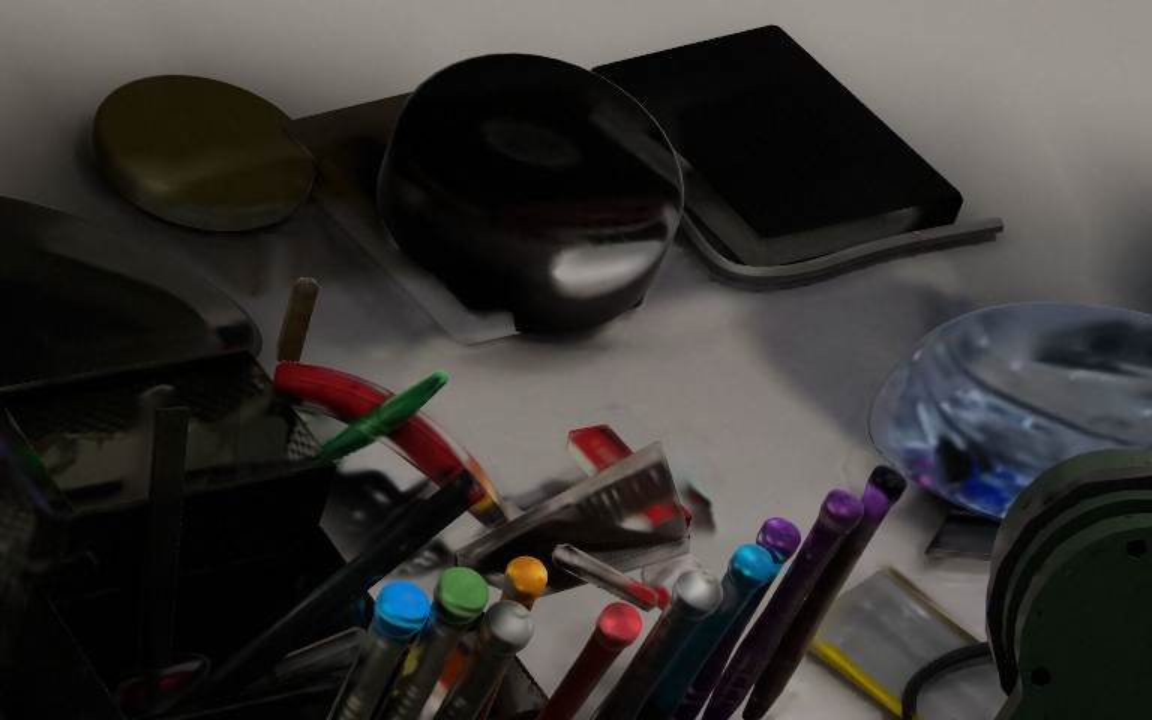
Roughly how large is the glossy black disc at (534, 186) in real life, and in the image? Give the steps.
True size ≈ 10.1 cm
Edge pixels: (405, 100), (659, 269)
Size in pixels = √((659 - 405)² + (269 - 100)²) = 305 px
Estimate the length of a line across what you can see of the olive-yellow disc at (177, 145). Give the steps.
True size ≈ 7.5 cm
Edge pixels: (93, 121), (311, 184)
Size in pixels = √((311 - 93)² + (184 - 121)²) = 227 px
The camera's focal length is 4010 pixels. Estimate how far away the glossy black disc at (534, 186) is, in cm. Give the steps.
Distance from the camera = focal length · true size / size in pixels = 4010 · 10.1 / 305 = 132.8 cm
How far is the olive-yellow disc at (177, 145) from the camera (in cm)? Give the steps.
Distance from the camera = focal length · true size / size in pixels = 4010 · 7.5 / 227 = 132.5 cm
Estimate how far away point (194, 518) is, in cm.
106.5
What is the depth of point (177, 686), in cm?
107.5
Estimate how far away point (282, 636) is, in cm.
105.7
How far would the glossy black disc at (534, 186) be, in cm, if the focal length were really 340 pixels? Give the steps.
Distance from the camera = focal length · true size / size in pixels = 340 · 10.1 / 305 = 11.3 cm
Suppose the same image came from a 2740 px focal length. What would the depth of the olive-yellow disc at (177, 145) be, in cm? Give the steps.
Distance from the camera = focal length · true size / size in pixels = 2740 · 7.5 / 227 = 90.5 cm
